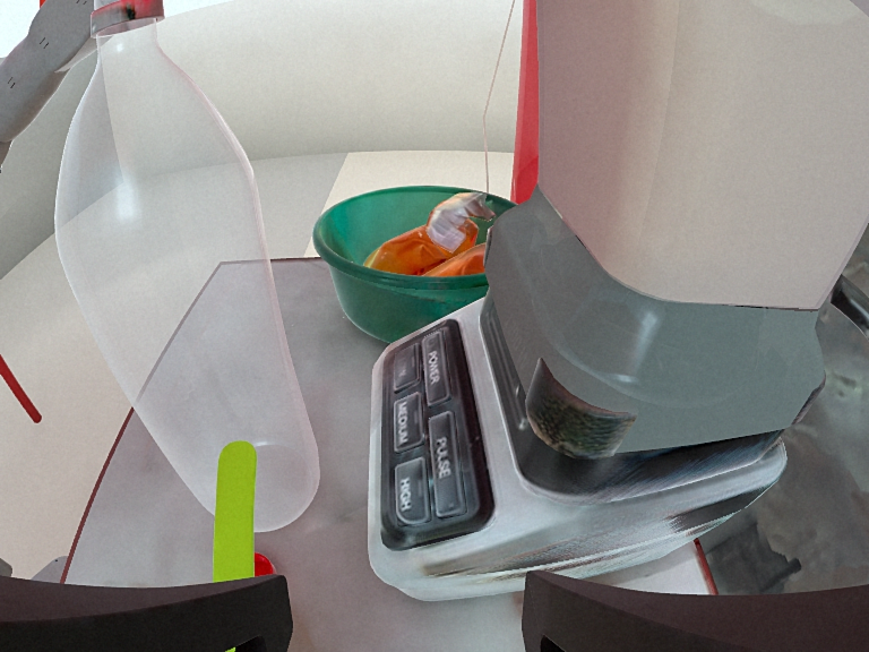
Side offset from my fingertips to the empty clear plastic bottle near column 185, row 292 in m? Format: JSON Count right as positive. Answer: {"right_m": -0.09}
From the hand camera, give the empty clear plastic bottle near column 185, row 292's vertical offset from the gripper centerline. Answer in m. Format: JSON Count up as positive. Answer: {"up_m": 0.07}
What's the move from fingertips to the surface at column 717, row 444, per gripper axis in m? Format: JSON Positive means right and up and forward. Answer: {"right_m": 0.12, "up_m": 0.01, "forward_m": 0.07}
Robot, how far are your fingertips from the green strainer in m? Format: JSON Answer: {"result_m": 0.11}
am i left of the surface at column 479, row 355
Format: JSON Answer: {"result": true}
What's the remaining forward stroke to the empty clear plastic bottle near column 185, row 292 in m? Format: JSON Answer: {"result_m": 0.07}
